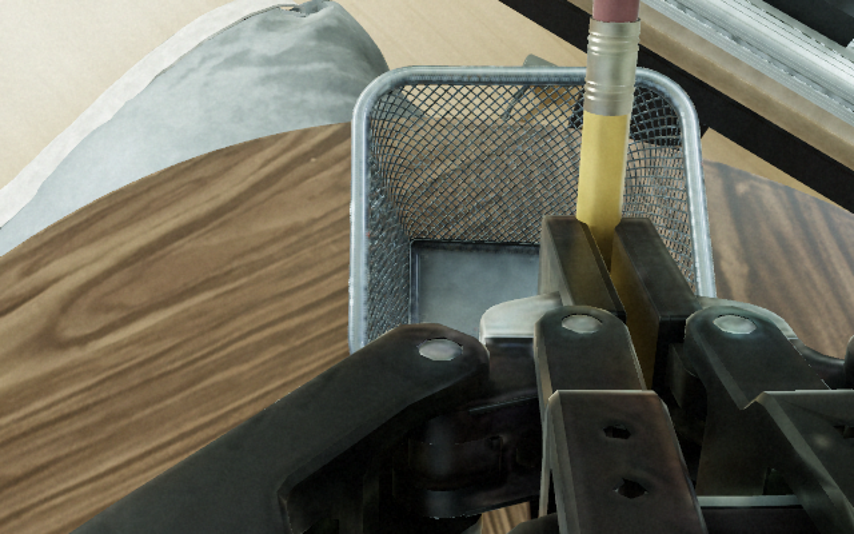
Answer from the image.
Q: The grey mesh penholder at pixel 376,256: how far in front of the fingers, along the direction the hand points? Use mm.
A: 129 mm
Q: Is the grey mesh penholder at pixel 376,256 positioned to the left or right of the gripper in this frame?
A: left
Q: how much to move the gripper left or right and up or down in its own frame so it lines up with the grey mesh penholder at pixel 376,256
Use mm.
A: 41 mm left and 54 mm down
